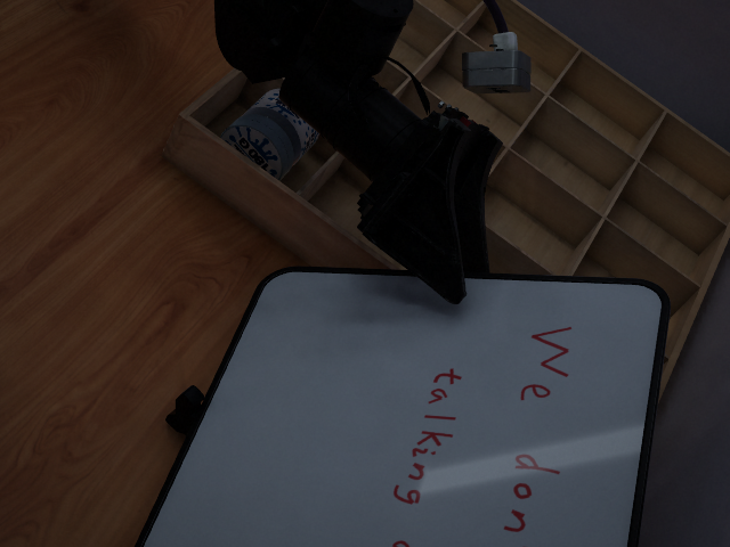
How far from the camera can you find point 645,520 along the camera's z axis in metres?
0.87

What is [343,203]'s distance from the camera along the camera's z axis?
1.06 m

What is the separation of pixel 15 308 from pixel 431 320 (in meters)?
0.29

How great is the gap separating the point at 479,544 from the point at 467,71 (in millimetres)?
322

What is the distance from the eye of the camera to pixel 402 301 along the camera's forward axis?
882mm

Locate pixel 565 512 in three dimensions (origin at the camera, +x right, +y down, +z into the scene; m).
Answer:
(0.116, 0.138, 0.721)

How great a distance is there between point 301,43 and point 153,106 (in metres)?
0.21

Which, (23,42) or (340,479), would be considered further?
(23,42)

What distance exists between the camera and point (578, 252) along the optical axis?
1.10 m

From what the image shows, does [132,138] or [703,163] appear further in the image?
[703,163]

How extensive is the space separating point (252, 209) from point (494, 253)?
0.21m

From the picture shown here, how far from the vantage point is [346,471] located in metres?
0.78

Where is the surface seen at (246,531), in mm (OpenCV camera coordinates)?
(-72, 157, 757)

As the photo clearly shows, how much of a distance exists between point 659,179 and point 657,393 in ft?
1.55

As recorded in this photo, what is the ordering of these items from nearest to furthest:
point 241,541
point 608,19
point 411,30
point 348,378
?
1. point 241,541
2. point 348,378
3. point 411,30
4. point 608,19

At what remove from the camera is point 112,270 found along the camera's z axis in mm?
923

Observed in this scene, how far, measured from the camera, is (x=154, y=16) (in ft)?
3.67

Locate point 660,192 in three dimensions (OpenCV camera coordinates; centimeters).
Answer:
(28.8, -7.9, 121.0)

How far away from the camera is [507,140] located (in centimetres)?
121.6

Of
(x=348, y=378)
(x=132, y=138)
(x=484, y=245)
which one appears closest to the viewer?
(x=348, y=378)

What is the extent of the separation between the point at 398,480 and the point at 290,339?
0.16 m

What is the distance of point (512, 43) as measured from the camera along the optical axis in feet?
2.89

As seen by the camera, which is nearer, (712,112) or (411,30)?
(411,30)
